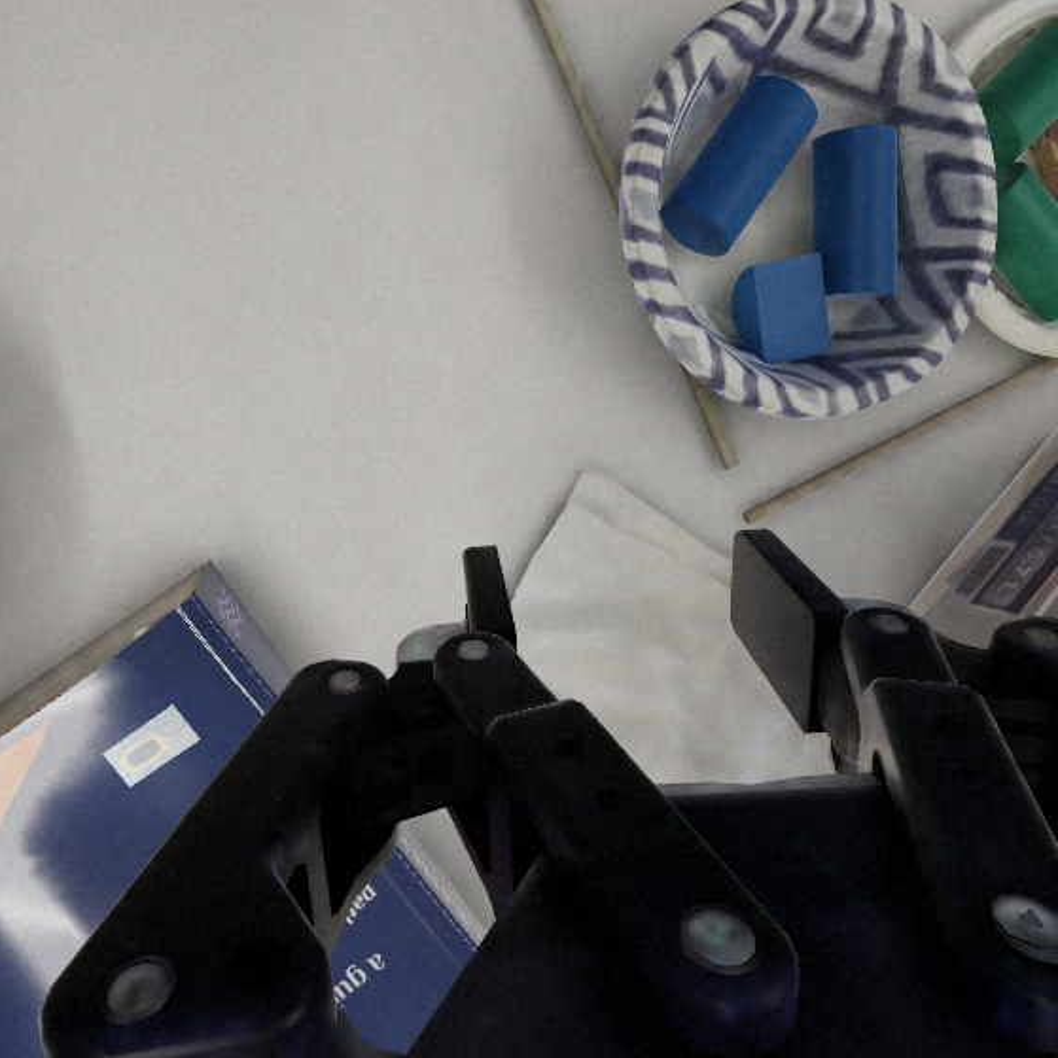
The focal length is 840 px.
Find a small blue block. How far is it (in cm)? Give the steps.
Position in the image: (799, 324)
Edge pixels: (772, 261), (790, 361)
Size in the image = √((790 - 772)² + (361 - 261)²) = 102 px
True size ≈ 3.8 cm
Depth = focal length × true size / size in the image = 840 × 3.8 / 102 = 31.3 cm
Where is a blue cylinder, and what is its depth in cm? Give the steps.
Position in the image: (765, 133)
Edge pixels: (707, 142), (772, 187)
Size in the image = √((772 - 707)² + (187 - 142)²) = 79 px
True size ≈ 2.9 cm
Depth = focal length × true size / size in the image = 840 × 2.9 / 79 = 30.8 cm
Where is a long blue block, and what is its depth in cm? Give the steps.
Position in the image: (846, 171)
Edge pixels: (854, 126), (854, 299)
Size in the image = 299 - 126 = 173 px
True size ≈ 6.2 cm
Depth = focal length × true size / size in the image = 840 × 6.2 / 173 = 30.1 cm
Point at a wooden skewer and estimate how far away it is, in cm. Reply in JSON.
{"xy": [551, 40], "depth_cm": 30.5}
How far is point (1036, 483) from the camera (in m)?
0.345
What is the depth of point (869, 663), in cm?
11.1
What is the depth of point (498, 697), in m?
0.108
